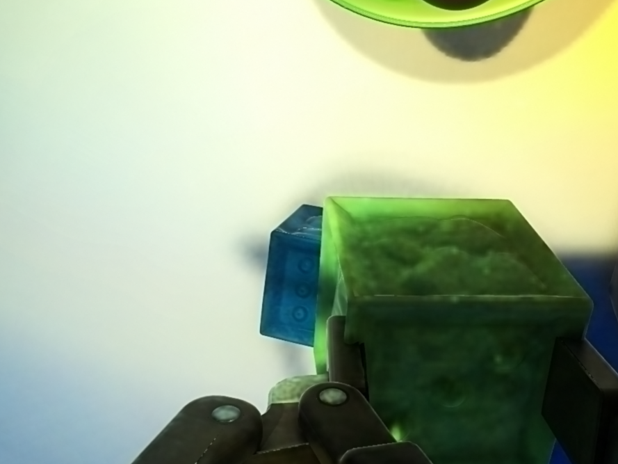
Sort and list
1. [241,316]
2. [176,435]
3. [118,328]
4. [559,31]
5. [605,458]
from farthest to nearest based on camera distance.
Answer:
1. [118,328]
2. [241,316]
3. [559,31]
4. [605,458]
5. [176,435]

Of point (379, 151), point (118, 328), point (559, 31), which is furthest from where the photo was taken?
point (118, 328)

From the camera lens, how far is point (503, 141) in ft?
1.093

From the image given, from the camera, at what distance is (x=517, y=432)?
0.169m

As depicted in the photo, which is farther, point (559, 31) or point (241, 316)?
point (241, 316)

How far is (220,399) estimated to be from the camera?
4.69 inches

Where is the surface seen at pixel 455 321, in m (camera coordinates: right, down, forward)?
(0.032, 0.020, 0.151)

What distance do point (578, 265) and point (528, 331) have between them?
8.08 inches

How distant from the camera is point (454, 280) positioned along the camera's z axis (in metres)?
0.158

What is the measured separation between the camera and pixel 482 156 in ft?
1.109

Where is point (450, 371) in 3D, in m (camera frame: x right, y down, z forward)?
(0.032, 0.032, 0.157)

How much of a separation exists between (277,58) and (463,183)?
11.4 cm

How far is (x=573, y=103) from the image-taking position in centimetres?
32.0

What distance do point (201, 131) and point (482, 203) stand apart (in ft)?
0.709

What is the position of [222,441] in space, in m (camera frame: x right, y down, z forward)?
(-0.014, 0.033, 0.108)

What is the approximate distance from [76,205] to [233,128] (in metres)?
0.113

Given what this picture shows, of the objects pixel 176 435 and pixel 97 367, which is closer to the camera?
pixel 176 435

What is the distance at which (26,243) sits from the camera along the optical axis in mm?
428

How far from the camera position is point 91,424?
456 millimetres

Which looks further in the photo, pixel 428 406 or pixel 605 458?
pixel 428 406

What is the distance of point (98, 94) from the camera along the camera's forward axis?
1.263 feet

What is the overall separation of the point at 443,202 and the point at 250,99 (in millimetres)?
193

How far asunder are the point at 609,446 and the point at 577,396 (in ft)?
0.042
